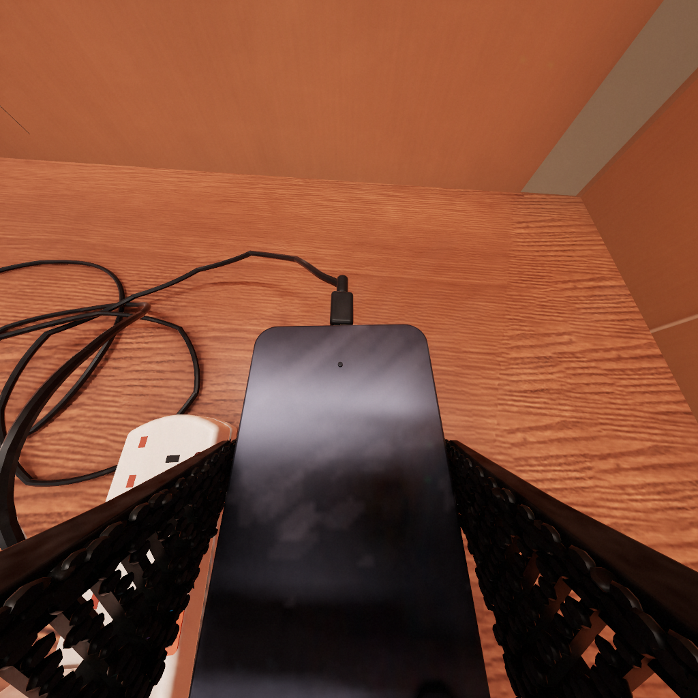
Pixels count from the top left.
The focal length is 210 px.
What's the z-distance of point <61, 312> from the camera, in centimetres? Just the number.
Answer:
20.5
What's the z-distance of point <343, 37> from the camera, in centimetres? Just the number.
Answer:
19.1
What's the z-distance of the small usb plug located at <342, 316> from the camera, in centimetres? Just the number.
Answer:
9.6
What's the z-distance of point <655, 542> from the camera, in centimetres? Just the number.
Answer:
14.2
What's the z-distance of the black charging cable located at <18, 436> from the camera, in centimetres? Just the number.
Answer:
7.2
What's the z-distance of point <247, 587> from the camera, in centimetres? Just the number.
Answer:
6.0
